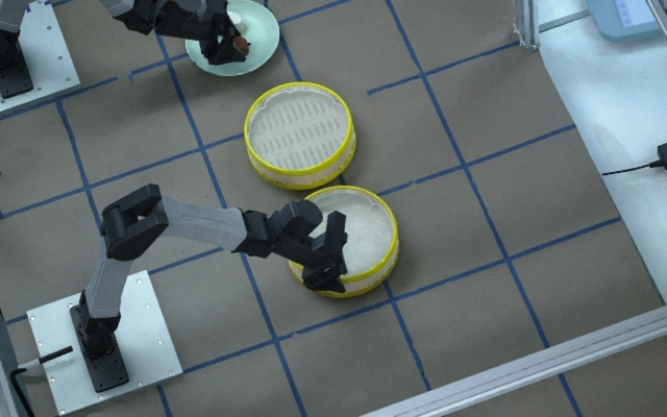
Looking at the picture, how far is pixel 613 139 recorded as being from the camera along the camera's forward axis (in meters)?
4.769

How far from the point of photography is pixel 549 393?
4.377m

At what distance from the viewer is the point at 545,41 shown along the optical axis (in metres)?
4.920

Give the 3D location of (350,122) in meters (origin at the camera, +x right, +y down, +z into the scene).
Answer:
(0.034, -0.172, 4.677)

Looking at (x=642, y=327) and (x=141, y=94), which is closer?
(x=642, y=327)

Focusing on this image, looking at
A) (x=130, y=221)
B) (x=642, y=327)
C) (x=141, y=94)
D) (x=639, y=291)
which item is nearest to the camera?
(x=642, y=327)

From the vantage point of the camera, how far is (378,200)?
4573mm

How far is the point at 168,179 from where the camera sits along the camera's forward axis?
15.512 ft

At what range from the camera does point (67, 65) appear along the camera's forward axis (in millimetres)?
4893

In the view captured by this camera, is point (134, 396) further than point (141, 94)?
No

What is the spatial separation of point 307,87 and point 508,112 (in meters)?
0.409

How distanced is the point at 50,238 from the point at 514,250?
36.56 inches

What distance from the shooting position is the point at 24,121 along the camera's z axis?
4.845m

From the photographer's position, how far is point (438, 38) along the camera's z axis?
485.1 centimetres

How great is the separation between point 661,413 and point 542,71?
0.817 metres

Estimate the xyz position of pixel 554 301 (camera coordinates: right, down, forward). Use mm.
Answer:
(425, 179, 4482)

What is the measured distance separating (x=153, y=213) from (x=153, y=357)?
0.428 meters

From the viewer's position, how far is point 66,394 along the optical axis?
175.85 inches

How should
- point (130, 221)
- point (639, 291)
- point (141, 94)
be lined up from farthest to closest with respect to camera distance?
point (141, 94), point (639, 291), point (130, 221)

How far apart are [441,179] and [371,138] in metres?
0.178

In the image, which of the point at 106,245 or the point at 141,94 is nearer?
the point at 106,245

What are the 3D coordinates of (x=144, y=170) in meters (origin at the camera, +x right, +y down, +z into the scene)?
(-0.384, -0.077, 4.747)

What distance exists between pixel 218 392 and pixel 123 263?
357 mm
